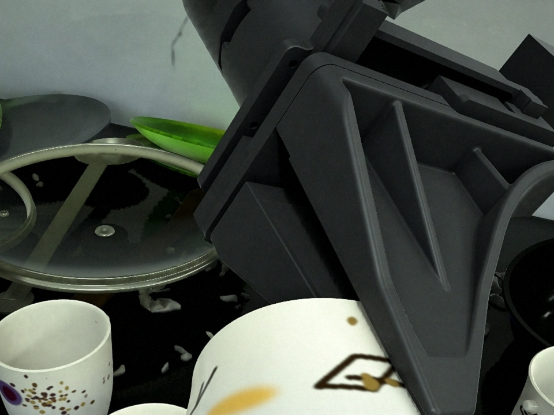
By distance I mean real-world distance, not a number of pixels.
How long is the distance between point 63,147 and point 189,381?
0.286 m

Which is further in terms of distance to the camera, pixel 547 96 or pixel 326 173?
pixel 547 96

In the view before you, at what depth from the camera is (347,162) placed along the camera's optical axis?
0.152m

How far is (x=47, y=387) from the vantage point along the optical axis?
0.383 meters

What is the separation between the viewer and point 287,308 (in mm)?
148

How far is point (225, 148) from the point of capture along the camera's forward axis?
191 mm

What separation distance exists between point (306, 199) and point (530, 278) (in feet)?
1.300

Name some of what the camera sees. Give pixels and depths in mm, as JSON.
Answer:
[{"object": "large glass lid", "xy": [102, 212], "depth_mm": 622}, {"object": "white cup", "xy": [54, 339], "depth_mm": 443}]

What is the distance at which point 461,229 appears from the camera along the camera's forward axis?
0.597 feet

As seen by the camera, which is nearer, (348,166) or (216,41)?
(348,166)

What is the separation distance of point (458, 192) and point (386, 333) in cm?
7.4

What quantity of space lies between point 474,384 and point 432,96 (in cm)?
8.4

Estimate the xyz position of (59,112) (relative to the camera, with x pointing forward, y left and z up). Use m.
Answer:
(0.875, 0.264, 0.115)

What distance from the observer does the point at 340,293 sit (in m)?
0.158

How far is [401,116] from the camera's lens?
0.568ft

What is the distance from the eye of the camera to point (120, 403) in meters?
0.461

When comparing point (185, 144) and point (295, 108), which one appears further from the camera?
point (185, 144)

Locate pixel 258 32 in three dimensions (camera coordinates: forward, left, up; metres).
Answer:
(0.226, 0.006, 0.055)
